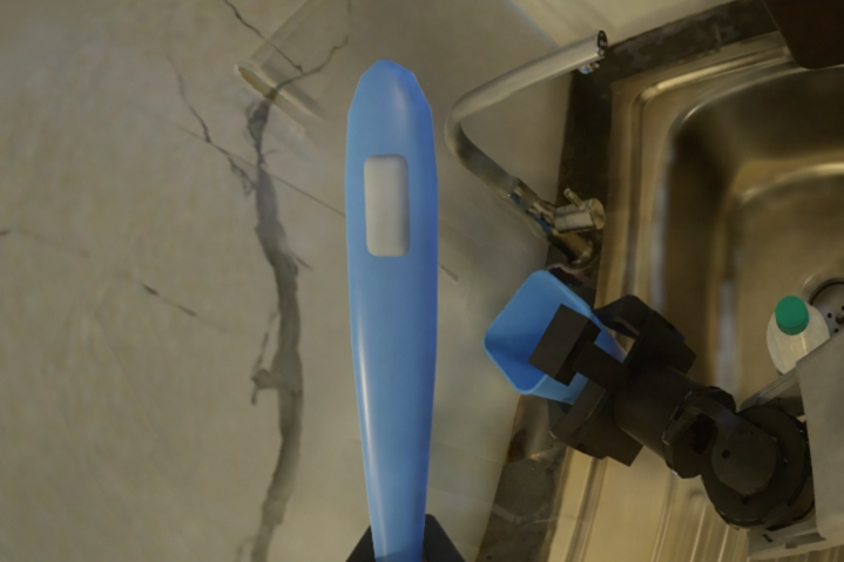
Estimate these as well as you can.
Along the line the hand is pointing, how far ahead of the fingertips does the steel sink tap spout at (474,157) lie, in inches?
Answer: approx. 13.0 in
Along the line the hand is pointing, how far ahead of the fingertips does the steel tap handle lie, in inches?
Answer: approx. 13.5 in
Where's the steel sink tap spout at (474,157) relative to the claw, left or right?
Answer: right
Is the steel sink tap spout at (474,157) higher or lower than the gripper's aim point in the wrist camera, and by what distance, in inches?
Answer: up 3.7 in
